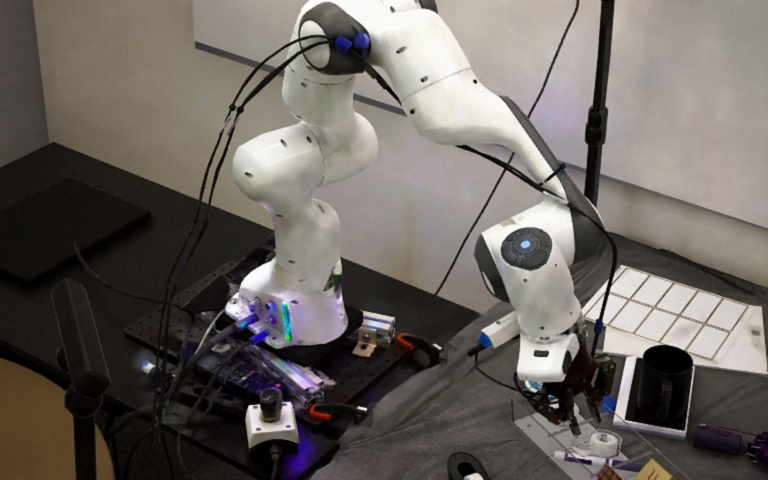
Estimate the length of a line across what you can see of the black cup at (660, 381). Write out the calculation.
Real span ≈ 8.0 cm
Edges: (640, 378), (688, 386)
Span in pixels = sqrt((688 - 640)^2 + (386 - 378)^2) = 49 px
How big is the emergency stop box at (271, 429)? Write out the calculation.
Real span ≈ 11.7 cm
Edges: (266, 388), (275, 460)
Span in pixels = sqrt((275 - 266)^2 + (460 - 388)^2) = 73 px
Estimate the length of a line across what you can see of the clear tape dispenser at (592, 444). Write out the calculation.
Real span ≈ 8.0 cm
Edges: (571, 444), (621, 444)
Span in pixels = 621 - 571 = 50 px
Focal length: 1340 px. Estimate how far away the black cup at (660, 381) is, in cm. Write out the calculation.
Distance from the camera = focal length * real span / span in pixels = 1340 * 8.0 / 49 = 218.8 cm
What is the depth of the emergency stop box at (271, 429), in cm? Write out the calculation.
Distance from the camera = focal length * real span / span in pixels = 1340 * 11.7 / 73 = 214.8 cm
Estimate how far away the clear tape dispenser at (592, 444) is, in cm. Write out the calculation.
Distance from the camera = focal length * real span / span in pixels = 1340 * 8.0 / 50 = 214.4 cm
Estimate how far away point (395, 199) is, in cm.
314.5
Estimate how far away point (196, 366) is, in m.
2.350
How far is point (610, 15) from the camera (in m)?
2.446
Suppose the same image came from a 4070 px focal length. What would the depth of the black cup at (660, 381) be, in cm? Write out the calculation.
Distance from the camera = focal length * real span / span in pixels = 4070 * 8.0 / 49 = 664.5 cm
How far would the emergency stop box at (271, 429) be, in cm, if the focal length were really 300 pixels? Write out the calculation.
Distance from the camera = focal length * real span / span in pixels = 300 * 11.7 / 73 = 48.1 cm
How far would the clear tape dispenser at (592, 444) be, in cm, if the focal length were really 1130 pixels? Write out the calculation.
Distance from the camera = focal length * real span / span in pixels = 1130 * 8.0 / 50 = 180.8 cm
